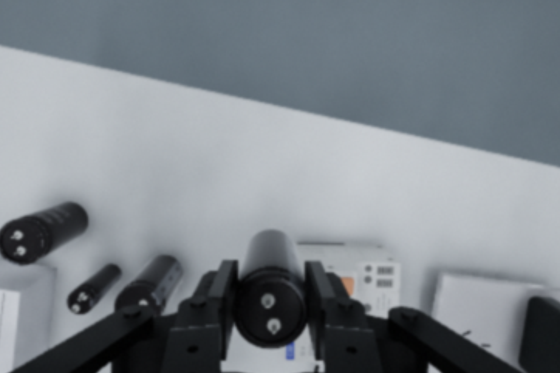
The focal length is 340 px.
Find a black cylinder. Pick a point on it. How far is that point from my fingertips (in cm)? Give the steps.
Where the fingertips would meet: pixel (271, 288), depth ≈ 14.4 cm
Black cylinder: pixel (268, 260), depth ≈ 14.3 cm
Forward = object depth - fingertip depth = 14.3 - 14.4 = -0.1 cm
Right of the fingertips ≈ -0.1 cm
Down from the fingertips ≈ -1.2 cm
Distance = √(forward² + right² + down²) = √((-0.1)² + (-0.1)² + (-1.2)²) = 1.2 cm
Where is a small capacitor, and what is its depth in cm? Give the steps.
Pixel: (79, 301)
Opposite edges: (69, 312), (117, 264)
Apparent size = √((117 - 69)² + (312 - 264)²) = 68 px
Real size ≈ 4.6 cm
Depth = focal length · real size / apparent size = 340 · 4.6 / 68 = 23.0 cm
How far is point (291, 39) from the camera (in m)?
0.96
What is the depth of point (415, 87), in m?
0.97
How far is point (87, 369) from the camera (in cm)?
7.9
